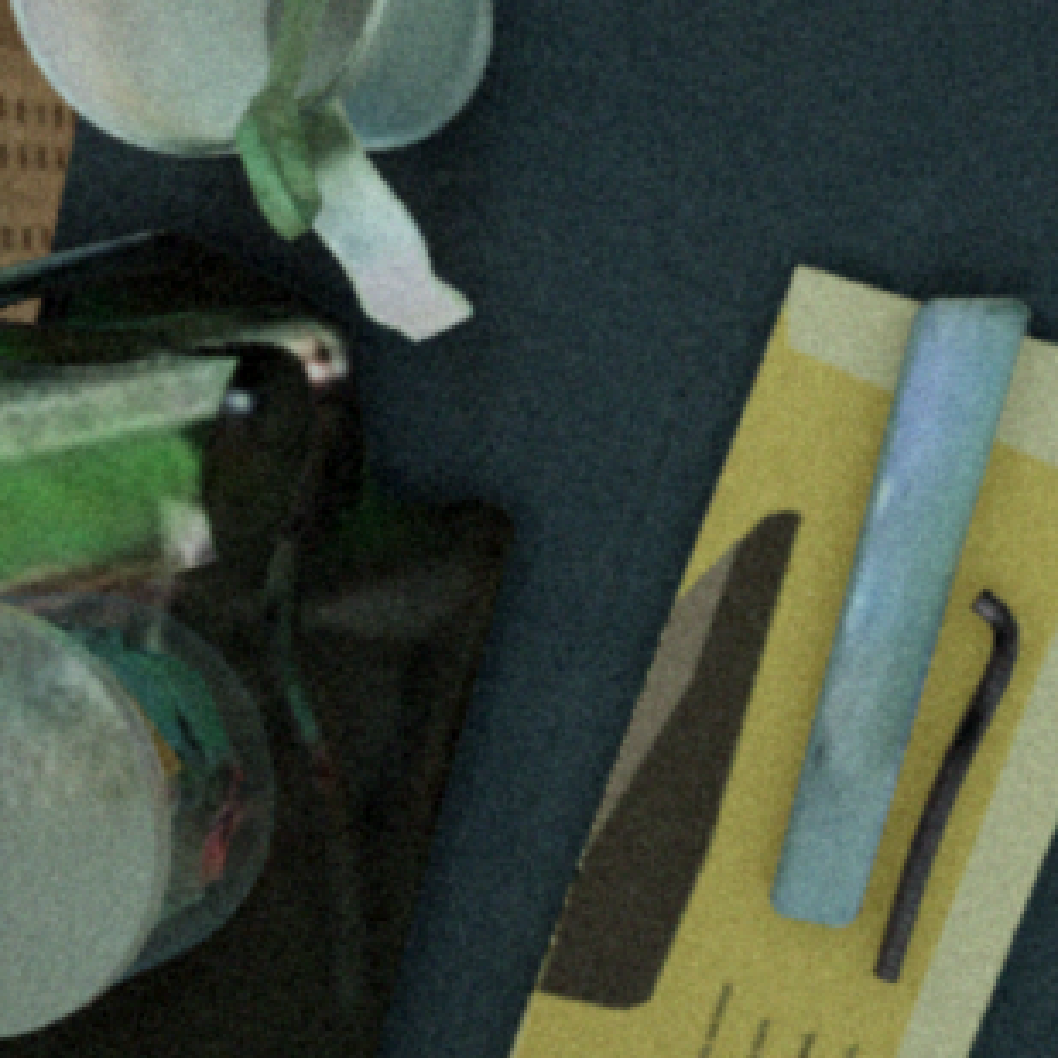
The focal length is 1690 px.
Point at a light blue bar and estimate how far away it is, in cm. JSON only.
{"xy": [915, 529], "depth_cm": 37.4}
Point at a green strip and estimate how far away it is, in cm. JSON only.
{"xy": [279, 135], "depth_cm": 29.1}
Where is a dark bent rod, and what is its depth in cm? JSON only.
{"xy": [1004, 631], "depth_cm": 37.5}
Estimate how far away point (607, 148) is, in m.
0.398
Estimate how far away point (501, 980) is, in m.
0.423
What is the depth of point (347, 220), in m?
0.307
